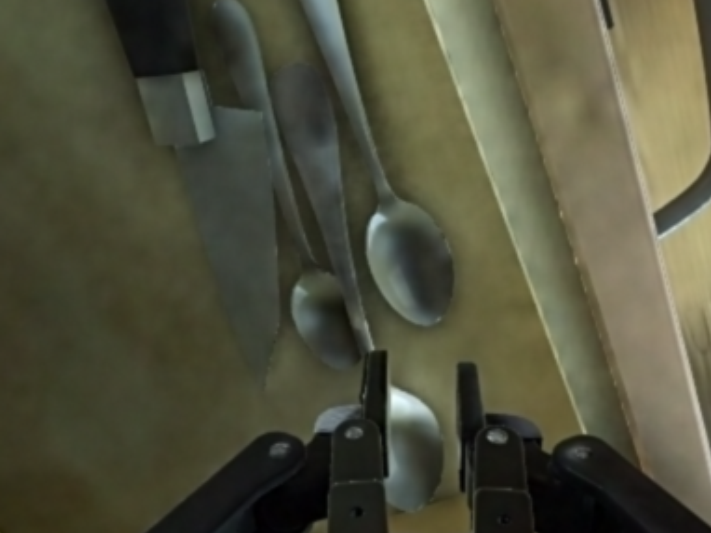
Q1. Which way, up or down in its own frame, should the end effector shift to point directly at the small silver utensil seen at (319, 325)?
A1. Down.

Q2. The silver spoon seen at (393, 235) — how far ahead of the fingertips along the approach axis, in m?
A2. 0.055 m forward.

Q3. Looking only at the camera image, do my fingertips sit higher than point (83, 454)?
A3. Yes.

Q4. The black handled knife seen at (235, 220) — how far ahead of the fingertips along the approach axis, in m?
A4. 0.052 m forward.

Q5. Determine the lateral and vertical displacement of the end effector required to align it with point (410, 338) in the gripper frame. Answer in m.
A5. 0.003 m left and 0.019 m down.

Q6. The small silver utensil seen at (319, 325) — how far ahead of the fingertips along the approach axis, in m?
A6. 0.056 m forward.

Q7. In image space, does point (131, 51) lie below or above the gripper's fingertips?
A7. Above.

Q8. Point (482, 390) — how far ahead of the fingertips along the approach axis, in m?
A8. 0.058 m forward.

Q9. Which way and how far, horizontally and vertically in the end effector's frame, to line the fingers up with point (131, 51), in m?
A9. 0.092 m left and 0.096 m up.

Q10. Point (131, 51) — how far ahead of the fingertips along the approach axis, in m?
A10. 0.043 m forward.

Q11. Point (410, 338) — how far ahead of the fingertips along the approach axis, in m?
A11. 0.058 m forward.

